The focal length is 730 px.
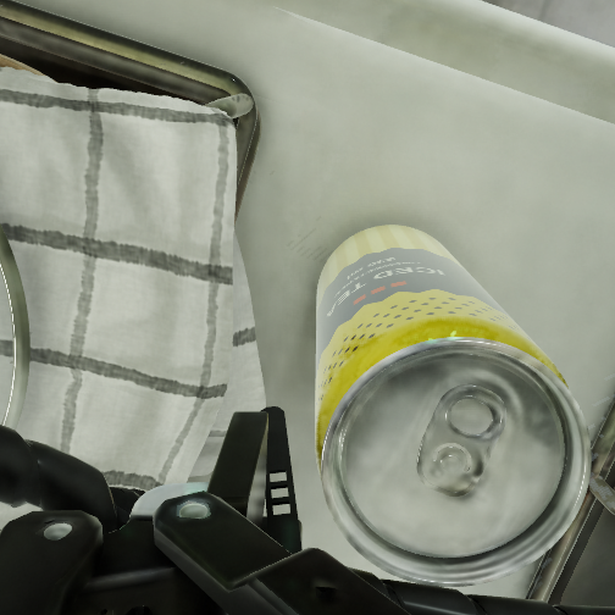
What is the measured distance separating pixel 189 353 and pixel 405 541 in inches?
4.01

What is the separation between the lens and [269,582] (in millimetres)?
88

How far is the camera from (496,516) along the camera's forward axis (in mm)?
151

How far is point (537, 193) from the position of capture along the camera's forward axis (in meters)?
0.275

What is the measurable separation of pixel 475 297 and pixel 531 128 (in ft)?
0.408

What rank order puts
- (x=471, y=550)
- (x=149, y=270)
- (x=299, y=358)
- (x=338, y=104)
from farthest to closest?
(x=299, y=358), (x=338, y=104), (x=149, y=270), (x=471, y=550)

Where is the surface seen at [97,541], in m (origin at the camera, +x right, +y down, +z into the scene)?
(-0.029, 0.032, 0.103)

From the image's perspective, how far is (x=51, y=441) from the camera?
24.0 cm

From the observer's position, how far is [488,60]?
26.0 centimetres

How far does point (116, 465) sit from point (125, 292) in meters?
0.058

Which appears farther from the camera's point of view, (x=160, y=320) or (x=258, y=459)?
(x=160, y=320)

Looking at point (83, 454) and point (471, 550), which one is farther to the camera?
point (83, 454)

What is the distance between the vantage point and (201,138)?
8.26 inches

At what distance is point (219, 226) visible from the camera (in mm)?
217

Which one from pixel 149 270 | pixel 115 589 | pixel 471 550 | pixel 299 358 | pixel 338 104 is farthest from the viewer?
pixel 299 358

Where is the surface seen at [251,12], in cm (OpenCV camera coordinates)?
(-2.0, -10.6, 26.2)

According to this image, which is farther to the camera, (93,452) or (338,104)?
(338,104)

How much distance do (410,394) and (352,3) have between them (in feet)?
0.541

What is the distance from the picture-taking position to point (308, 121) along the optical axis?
0.884 feet

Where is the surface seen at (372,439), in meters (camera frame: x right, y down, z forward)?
(0.013, 0.027, 0.147)

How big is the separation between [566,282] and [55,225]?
0.188m

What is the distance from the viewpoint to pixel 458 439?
144mm

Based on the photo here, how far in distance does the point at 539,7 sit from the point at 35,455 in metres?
1.159
